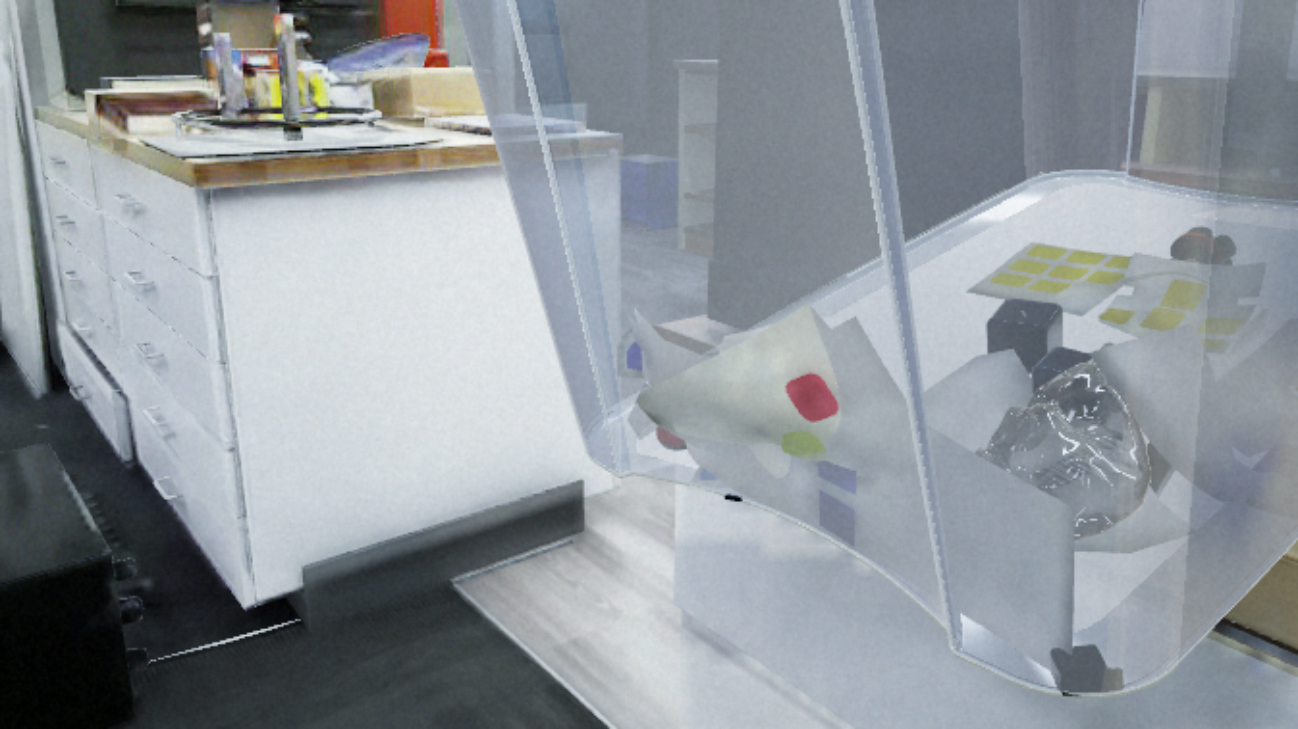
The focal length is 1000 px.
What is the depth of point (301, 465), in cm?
175.3
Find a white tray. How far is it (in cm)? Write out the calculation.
Location: (213, 145)
Edge pixels: (152, 148), (420, 136)
Span in the image = √((420 − 152)² + (148 − 136)²) = 268 px
Real span ≈ 45.0 cm
Distance = focal length × real span ÷ span in the image = 1000 × 45.0 ÷ 268 = 167.9 cm
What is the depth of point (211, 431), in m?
1.744
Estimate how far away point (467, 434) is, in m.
1.949
